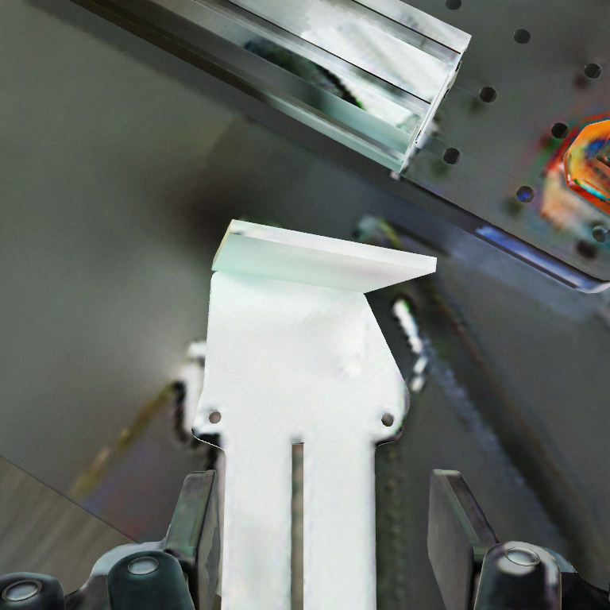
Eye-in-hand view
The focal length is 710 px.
Prompt: Which of these two is further from the camera: the white bracket near (289,351), pixel (434,474)?
Response: The white bracket near (289,351).

Prompt: Which of these two is further from the camera: pixel (14,593), pixel (349,349)?
Response: Pixel (349,349).

Prompt: Report the point-to-point distance between the white bracket near (289,351) and pixel (14,593). In metres, please.
Response: 0.114 m.

Prompt: If I'm looking through this camera, how far away is pixel (381,258), in metres?
Response: 0.189 m.

Prompt: Next, the distance between pixel (244,333) and pixel (381,258). In metres, please.
Response: 0.050 m.

Prompt: distance camera pixel (368,410)
In metres, please.
Response: 0.207 m.

